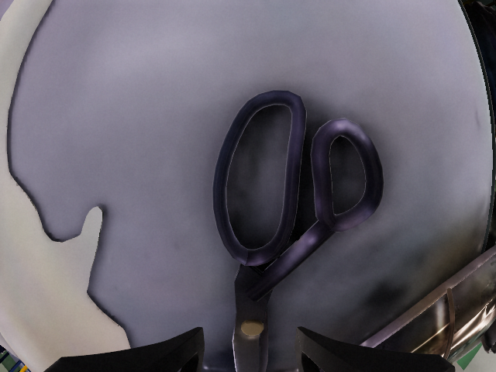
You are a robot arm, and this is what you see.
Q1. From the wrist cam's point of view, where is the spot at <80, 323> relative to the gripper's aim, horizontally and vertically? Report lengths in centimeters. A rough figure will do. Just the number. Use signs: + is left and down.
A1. 13, 3

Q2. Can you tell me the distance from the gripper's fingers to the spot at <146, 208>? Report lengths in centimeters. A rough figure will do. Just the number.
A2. 8

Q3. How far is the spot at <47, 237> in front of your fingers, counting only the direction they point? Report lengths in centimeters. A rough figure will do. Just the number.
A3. 1

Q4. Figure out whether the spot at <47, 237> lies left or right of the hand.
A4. left

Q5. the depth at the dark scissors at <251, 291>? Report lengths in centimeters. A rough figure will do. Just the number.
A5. 10

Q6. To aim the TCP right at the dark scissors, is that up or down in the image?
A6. up

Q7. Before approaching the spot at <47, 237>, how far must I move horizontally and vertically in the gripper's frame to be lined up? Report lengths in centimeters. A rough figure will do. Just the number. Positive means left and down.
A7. 14, -4

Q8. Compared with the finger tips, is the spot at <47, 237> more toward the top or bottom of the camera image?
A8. top

